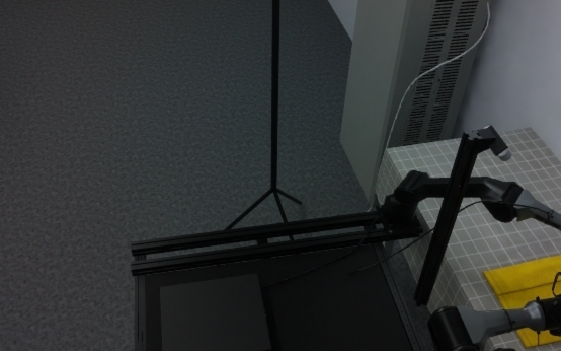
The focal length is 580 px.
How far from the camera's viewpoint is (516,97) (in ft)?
7.132

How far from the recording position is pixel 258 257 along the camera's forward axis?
1.682m

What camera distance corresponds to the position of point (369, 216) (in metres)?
1.776

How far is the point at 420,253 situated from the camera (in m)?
1.831

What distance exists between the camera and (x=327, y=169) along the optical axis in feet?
9.958

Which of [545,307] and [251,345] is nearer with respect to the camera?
[545,307]

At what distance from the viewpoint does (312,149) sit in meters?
3.151

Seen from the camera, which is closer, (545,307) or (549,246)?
(545,307)

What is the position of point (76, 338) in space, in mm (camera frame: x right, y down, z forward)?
(-804, 640, 2305)

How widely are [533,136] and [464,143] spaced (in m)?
1.032

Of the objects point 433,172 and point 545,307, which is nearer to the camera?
point 545,307

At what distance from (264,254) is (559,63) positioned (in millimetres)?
1170

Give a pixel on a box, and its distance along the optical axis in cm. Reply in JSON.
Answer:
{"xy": [213, 324], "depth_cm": 144.4}

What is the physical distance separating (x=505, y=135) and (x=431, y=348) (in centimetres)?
88.6

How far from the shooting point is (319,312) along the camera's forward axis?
5.093ft

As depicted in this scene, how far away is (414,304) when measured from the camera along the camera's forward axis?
243.7 cm

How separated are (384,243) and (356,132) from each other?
2.566 feet

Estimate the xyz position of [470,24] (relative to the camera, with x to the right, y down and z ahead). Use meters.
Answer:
(0.738, -0.585, 2.230)
